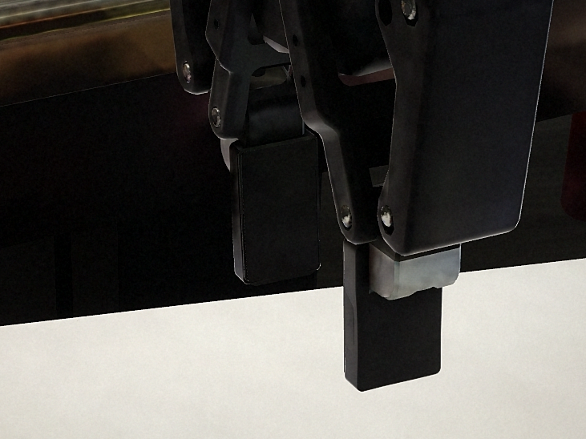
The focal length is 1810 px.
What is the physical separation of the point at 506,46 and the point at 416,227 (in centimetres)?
4.1

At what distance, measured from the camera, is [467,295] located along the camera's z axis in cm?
72.0

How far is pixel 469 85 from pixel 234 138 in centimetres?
11.0

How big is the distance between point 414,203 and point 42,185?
43.2cm

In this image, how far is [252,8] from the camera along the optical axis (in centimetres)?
41.5

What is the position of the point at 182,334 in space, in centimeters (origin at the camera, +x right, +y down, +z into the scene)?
(-4.2, 4.4, 68.8)

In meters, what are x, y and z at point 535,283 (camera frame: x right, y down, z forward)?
(0.097, 0.026, 0.729)

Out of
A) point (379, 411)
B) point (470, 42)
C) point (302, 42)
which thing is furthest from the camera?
point (379, 411)

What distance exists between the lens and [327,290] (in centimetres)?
71.9

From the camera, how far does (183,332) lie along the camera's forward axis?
0.689 metres

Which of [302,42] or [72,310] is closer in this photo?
[302,42]

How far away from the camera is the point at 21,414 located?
2.095ft

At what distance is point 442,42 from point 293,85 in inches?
4.47

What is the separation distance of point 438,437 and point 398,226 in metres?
0.281

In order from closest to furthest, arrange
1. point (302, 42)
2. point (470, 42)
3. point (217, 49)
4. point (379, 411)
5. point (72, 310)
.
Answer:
point (470, 42) → point (302, 42) → point (217, 49) → point (379, 411) → point (72, 310)

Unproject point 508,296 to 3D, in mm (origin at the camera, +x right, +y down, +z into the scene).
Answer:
(85, 31, 720)

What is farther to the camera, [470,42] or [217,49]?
[217,49]

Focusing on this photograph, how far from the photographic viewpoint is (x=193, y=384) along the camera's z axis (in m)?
0.659

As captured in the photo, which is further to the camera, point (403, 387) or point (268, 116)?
point (403, 387)

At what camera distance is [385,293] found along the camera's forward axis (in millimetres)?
388

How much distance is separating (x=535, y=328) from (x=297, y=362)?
97mm

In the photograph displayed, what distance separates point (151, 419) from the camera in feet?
2.095

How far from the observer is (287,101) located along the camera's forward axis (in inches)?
17.59
